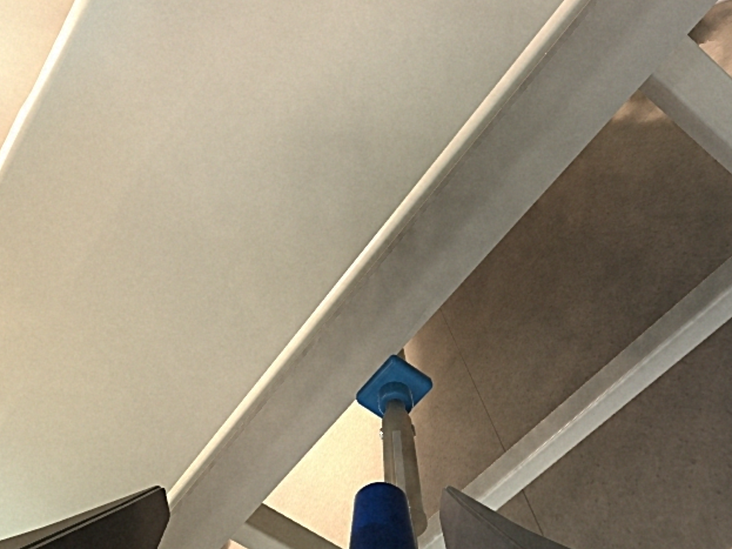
| gap fingertips the spot at pixel 212,0 | 9 inches. |
| EE vertical move in image to aim at the spot at pixel 217,530 | Down. |
| sideways offset of the spot at pixel 217,530 from fingertips | Left: 5 inches. |
| claw tip to the spot at pixel 46,461 distance | 11 inches. |
| depth to the spot at pixel 217,530 | 15 inches. |
